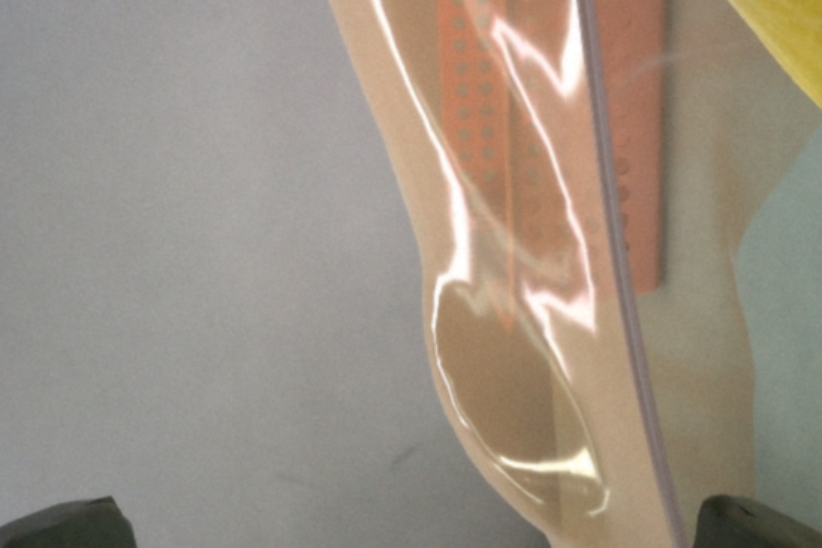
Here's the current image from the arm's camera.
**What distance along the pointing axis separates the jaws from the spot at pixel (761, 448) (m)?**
0.247

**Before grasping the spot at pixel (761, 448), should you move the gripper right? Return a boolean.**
true

